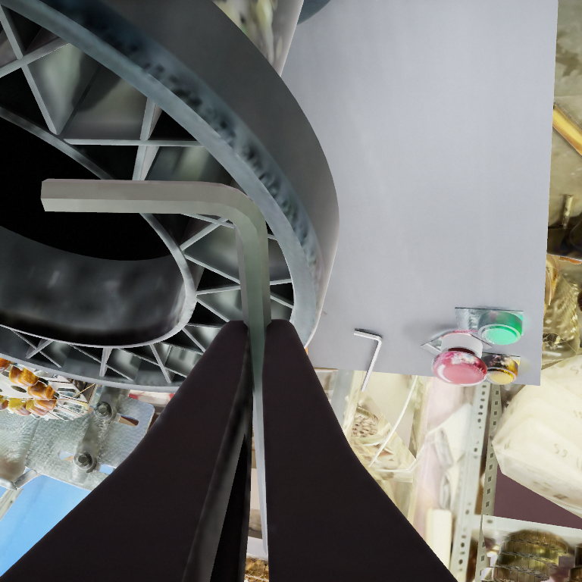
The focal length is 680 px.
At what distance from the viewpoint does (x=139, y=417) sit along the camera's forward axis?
489 millimetres

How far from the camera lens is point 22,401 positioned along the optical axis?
1.419 ft

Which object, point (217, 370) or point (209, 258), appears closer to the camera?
point (217, 370)

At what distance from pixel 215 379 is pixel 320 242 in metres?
0.071

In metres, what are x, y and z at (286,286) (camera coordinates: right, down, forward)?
(-0.001, -0.001, 0.154)

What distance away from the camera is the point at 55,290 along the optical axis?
0.209 metres

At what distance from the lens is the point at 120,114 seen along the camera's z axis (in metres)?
0.122

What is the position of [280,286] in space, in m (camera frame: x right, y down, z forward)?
(-0.002, -0.001, 0.154)

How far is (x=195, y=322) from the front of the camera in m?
0.173

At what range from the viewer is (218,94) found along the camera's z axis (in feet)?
0.361

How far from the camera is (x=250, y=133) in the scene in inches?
4.52

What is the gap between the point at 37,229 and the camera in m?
0.217

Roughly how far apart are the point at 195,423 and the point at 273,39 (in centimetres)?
14.5

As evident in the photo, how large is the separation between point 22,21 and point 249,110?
3.8 cm

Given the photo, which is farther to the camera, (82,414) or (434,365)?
(434,365)

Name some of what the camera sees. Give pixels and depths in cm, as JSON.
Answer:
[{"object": "red button", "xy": [460, 373], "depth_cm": 48.1}, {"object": "green button", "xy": [497, 333], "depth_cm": 45.5}, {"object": "silver hex key", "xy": [379, 339], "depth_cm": 51.6}, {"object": "yellow button", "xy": [505, 375], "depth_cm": 50.1}]

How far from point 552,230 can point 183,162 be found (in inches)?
62.13

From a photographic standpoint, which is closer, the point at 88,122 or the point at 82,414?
the point at 88,122
